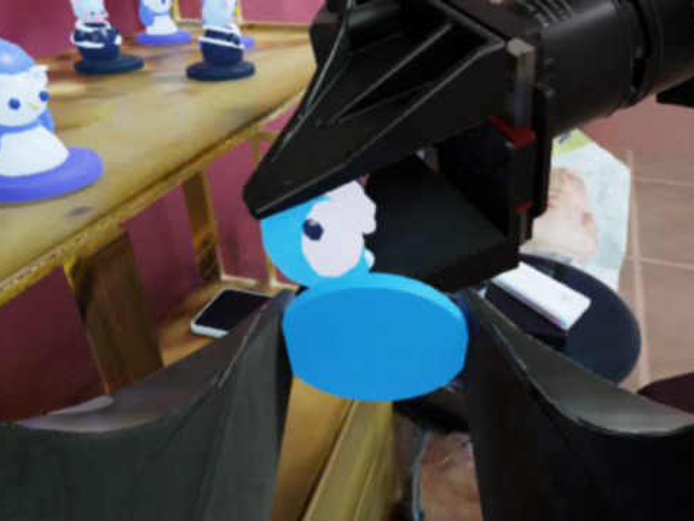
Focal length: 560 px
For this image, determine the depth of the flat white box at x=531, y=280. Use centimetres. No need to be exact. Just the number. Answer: 82
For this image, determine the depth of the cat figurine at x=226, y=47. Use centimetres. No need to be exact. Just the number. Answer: 36
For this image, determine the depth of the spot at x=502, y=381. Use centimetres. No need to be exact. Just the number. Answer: 10
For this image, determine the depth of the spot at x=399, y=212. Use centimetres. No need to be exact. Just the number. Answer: 22
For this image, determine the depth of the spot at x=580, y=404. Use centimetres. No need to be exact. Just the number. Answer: 7
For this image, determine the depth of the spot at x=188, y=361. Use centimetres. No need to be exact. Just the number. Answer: 10
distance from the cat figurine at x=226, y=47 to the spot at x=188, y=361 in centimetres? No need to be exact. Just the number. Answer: 31
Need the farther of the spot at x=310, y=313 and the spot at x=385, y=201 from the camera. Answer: spot at x=385, y=201
